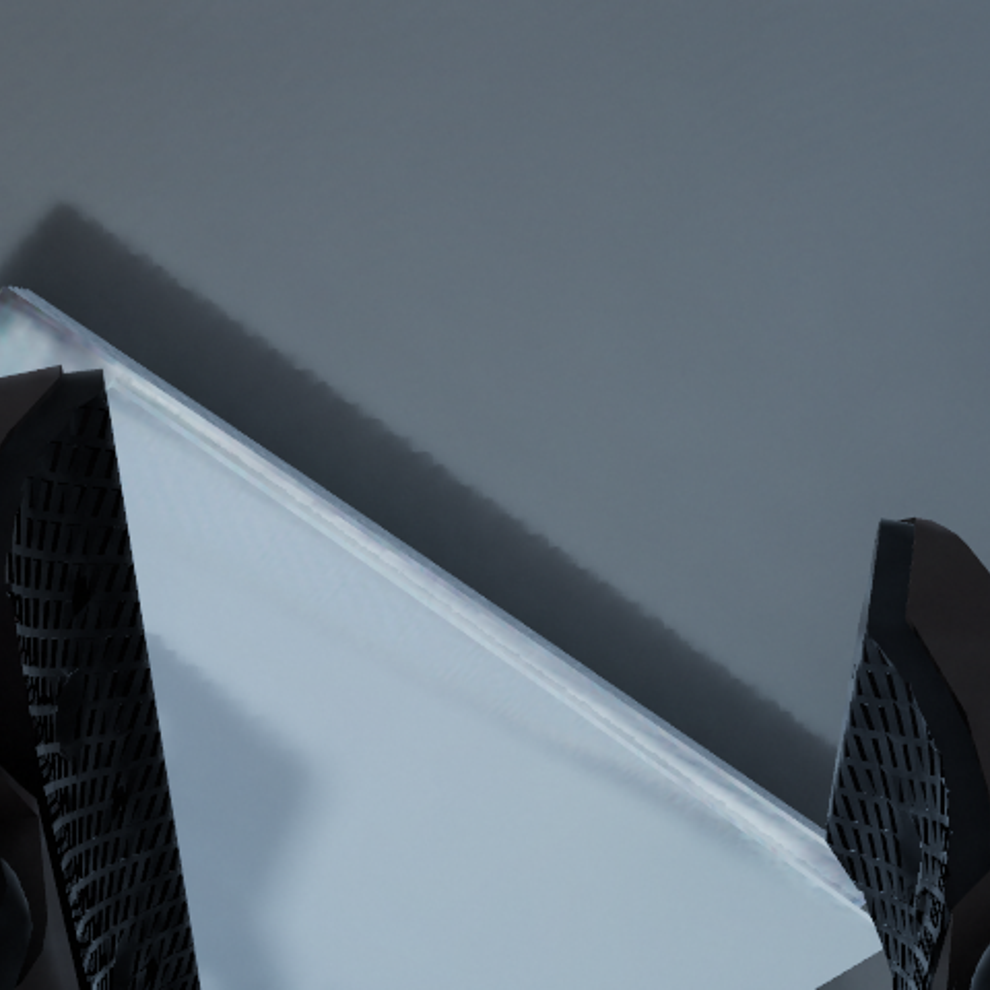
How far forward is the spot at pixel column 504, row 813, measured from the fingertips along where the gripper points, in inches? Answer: About 2.5 inches.
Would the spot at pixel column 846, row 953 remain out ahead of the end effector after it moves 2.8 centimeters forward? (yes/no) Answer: Yes.
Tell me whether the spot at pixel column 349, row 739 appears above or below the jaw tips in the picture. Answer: Below.
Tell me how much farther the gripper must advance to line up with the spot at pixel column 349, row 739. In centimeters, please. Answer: About 6.3 centimeters.
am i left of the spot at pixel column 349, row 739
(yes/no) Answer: No.
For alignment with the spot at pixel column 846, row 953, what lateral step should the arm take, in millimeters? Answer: Right by 53 millimeters.
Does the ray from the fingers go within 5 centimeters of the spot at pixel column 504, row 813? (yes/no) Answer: No.
